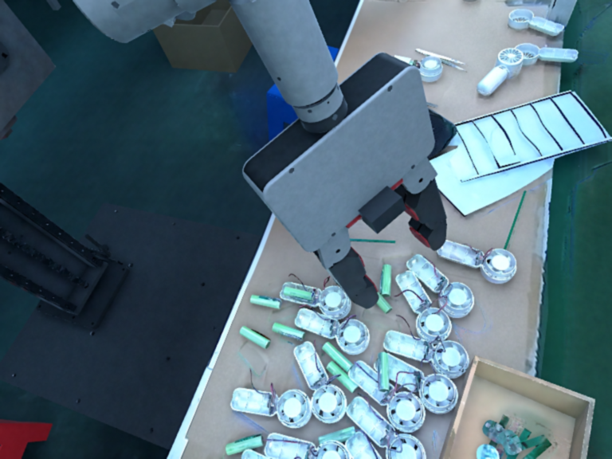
Estimate how far point (355, 191) lies from the shell seen at (568, 56) in the physical scene. Reply in plain English.
Somewhere around 67.7 cm.
I need to know which of the fan seen at (312, 321) and the box seen at (473, 406) is farther from the camera. Reply in plain English.
The fan, it's more distant.
What distance separates point (523, 143) from the camera? Reply in plain English.
About 72.9 cm from the camera.
Estimate depth: the shell seen at (568, 56). Reply in plain English.
The depth is 80.6 cm.
Camera-to-point (452, 170) range? Reply in plain English.
Roughly 72.5 cm from the viewpoint.
Checking: how far is point (355, 191) from my camera right now? Reply in plain English.
Estimated at 40.8 cm.
If I'm looking through this camera, how far away is point (221, 405)? Reply in plain English.
59.5 cm or so.
